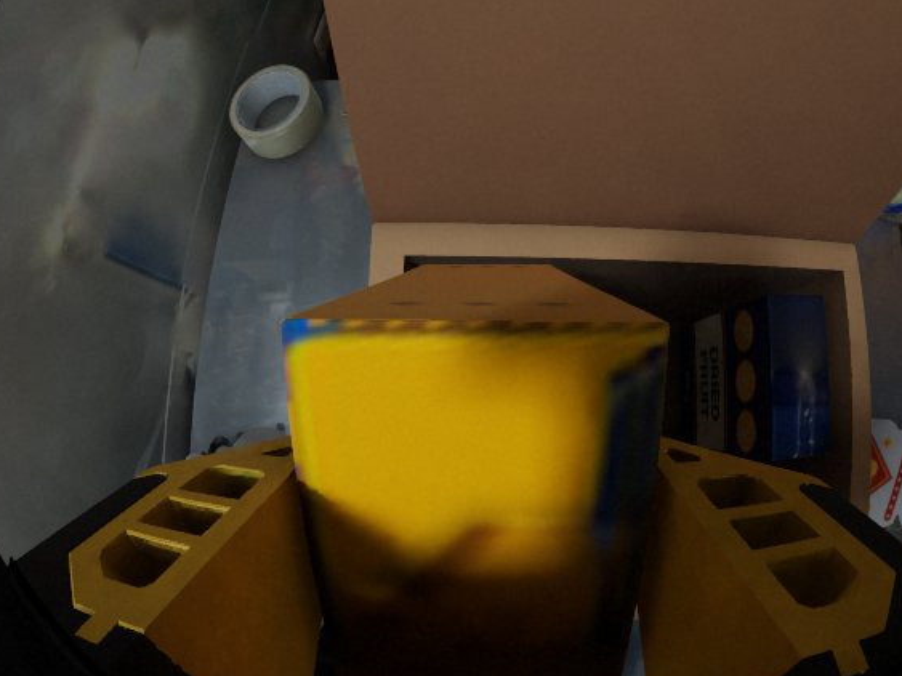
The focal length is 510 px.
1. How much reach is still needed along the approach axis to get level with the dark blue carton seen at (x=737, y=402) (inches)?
8 inches
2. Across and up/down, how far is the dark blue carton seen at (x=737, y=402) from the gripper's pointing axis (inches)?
Right 7 inches / down 6 inches
